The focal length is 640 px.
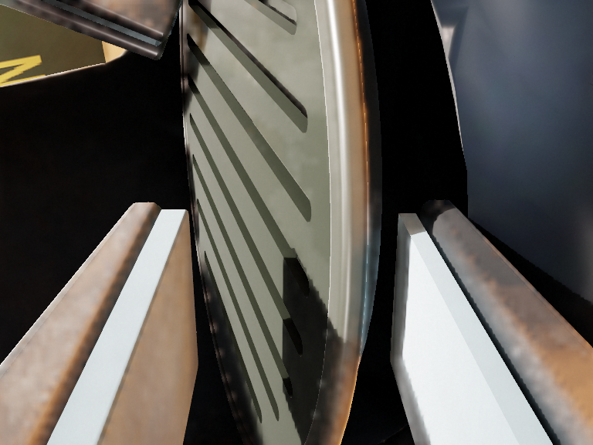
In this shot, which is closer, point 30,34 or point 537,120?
point 537,120

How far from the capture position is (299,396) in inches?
3.47

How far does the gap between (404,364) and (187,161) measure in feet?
0.38

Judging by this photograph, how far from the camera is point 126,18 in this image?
0.13 metres

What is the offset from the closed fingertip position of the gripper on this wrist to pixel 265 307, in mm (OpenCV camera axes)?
(-5, 6, 24)

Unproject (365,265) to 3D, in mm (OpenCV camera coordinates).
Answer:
(7, 4, 66)

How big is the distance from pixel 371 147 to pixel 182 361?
3.1cm

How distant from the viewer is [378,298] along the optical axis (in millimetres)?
129

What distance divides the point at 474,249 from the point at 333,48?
0.02 meters

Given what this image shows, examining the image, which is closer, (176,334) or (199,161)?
(176,334)

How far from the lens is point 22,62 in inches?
14.47

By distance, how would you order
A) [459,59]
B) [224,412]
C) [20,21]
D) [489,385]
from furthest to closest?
[20,21] > [224,412] > [459,59] > [489,385]

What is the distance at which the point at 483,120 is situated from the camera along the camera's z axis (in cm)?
6.5

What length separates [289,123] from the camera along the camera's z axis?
80mm

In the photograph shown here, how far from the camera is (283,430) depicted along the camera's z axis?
0.10 metres

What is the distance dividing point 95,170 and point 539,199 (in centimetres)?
13.4

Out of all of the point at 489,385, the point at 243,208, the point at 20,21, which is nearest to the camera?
the point at 489,385

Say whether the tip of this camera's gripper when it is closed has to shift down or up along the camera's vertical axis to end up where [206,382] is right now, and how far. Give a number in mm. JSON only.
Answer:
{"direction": "down", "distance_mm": 30}

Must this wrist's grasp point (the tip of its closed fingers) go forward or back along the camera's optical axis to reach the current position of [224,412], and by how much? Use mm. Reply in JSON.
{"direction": "forward", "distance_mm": 67}

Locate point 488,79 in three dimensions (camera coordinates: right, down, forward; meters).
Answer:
(0.019, -0.014, 0.063)

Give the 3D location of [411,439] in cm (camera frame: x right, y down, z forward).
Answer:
(1.6, 3.0, 8.9)

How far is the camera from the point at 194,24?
0.14 metres

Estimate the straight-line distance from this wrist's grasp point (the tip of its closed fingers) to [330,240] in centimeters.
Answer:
1.3

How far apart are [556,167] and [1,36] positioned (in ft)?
1.18

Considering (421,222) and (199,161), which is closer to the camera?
(421,222)

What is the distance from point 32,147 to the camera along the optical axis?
0.541 ft

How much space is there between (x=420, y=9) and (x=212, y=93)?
5.3 cm
